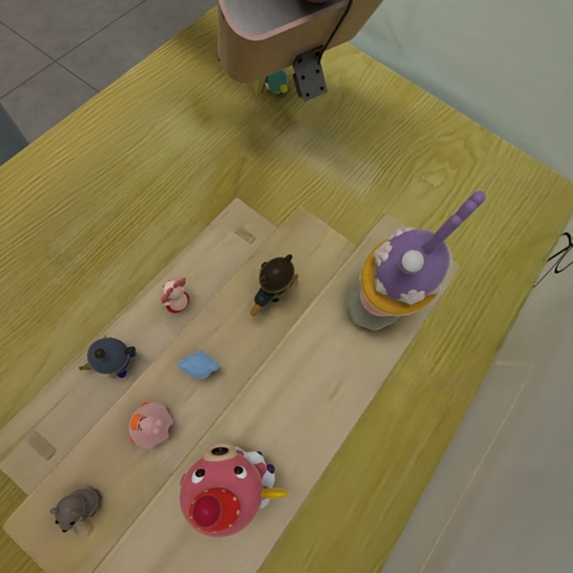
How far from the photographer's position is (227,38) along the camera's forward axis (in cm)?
31.8

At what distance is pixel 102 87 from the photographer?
1.413 meters

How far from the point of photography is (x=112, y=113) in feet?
1.575

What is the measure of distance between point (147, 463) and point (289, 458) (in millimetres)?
105

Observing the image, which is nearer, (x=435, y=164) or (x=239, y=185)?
(x=239, y=185)

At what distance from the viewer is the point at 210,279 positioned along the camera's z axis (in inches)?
14.47

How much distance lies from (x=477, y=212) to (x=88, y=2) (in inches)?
69.19

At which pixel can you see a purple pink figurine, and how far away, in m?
[396, 270], 0.178 m

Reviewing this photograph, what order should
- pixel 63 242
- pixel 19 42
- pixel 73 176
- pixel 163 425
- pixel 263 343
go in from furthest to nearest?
pixel 19 42 → pixel 73 176 → pixel 63 242 → pixel 263 343 → pixel 163 425

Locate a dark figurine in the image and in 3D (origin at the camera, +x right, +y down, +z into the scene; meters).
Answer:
(271, 271), at (-0.009, -0.009, 0.256)

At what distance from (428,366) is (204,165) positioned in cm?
32.9

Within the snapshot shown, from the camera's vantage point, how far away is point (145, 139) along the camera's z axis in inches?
18.58

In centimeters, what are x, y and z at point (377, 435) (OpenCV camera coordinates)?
(8.5, 14.0, 38.1)

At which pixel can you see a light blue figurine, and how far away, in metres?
[202,362], 0.259 metres

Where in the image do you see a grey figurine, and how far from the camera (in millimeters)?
(78, 503), 223 millimeters

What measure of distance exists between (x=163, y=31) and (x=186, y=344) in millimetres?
1648

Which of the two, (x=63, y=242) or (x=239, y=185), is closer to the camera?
(x=63, y=242)

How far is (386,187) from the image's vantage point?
0.483 m

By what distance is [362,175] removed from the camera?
1.593 feet

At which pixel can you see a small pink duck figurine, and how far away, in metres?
(153,424), 0.235 metres

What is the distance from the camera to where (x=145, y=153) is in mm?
465

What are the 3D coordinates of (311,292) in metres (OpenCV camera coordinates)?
(0.019, 0.004, 0.312)
